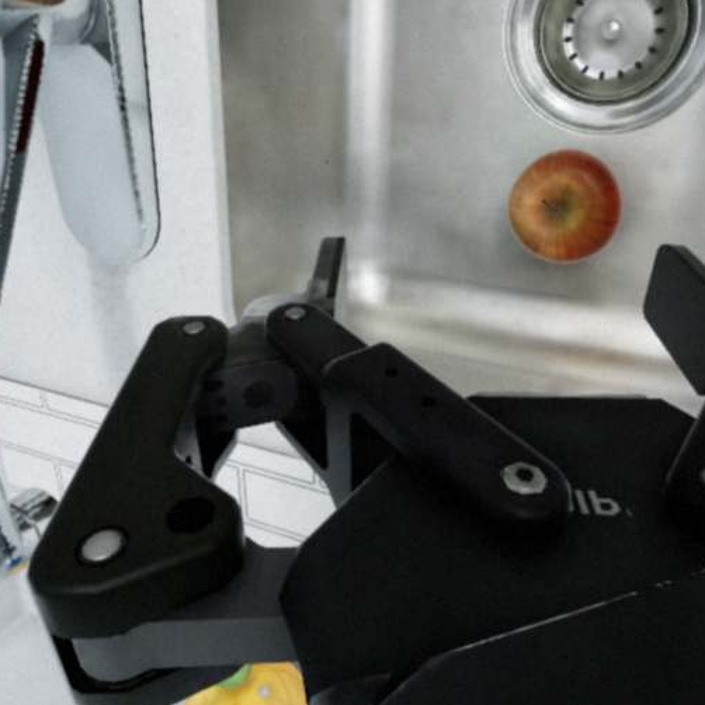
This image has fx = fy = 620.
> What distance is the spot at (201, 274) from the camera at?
Approx. 12.6 inches.
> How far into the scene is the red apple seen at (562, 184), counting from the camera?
Approx. 12.4 inches.
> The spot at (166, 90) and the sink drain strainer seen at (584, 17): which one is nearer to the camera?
The spot at (166, 90).
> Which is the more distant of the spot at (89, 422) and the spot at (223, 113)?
The spot at (89, 422).
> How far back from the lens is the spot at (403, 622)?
Approx. 2.7 inches.
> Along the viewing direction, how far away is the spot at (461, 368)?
Approx. 14.6 inches.
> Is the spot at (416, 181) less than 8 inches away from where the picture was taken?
No.
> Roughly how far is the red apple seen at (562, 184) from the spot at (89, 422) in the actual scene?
Approx. 12.4 inches.
